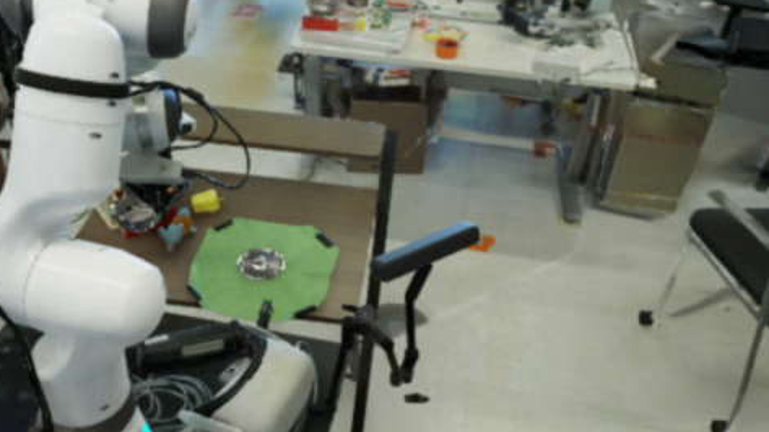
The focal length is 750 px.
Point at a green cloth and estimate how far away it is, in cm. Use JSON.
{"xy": [306, 262], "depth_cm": 161.0}
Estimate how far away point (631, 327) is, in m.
2.534
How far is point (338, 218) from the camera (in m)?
1.739
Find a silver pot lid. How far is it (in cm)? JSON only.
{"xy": [262, 260], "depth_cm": 157.8}
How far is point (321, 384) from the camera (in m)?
1.271
